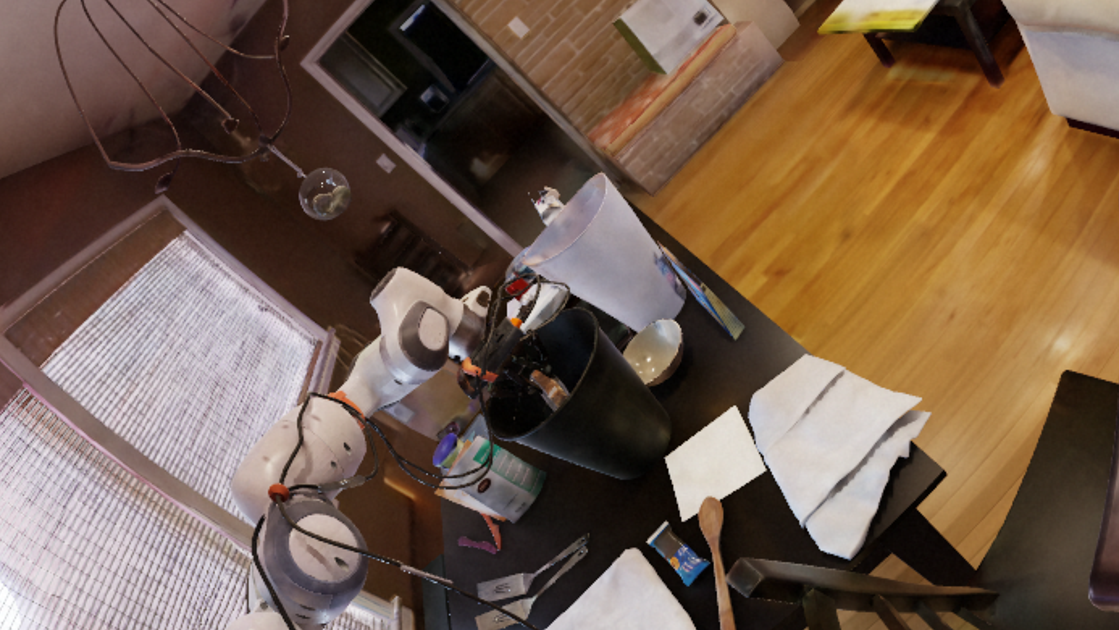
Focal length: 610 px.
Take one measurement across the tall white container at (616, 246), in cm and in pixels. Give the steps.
True size: about 34.9 cm
Opposite edges: (558, 214), (675, 316)
Size in pixels = sqrt((675 - 558)^2 + (316 - 214)^2) = 155 px
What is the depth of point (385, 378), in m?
0.831
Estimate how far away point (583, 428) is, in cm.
96.2
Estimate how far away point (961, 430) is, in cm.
136.2
